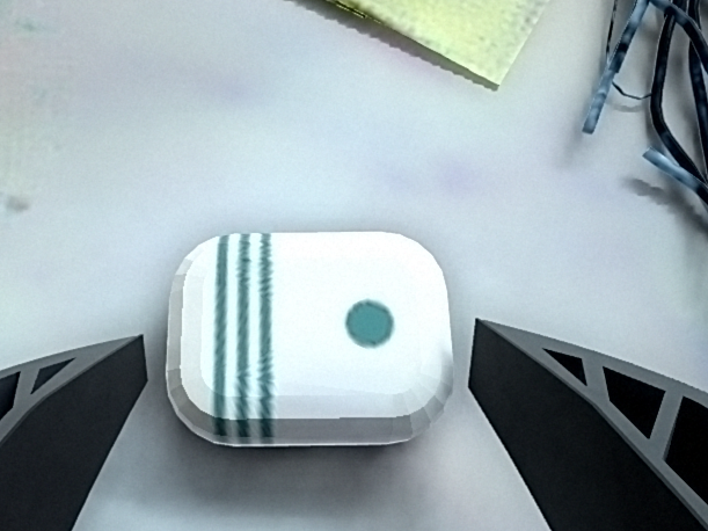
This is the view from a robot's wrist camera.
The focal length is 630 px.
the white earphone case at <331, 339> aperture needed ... 5.8 centimeters
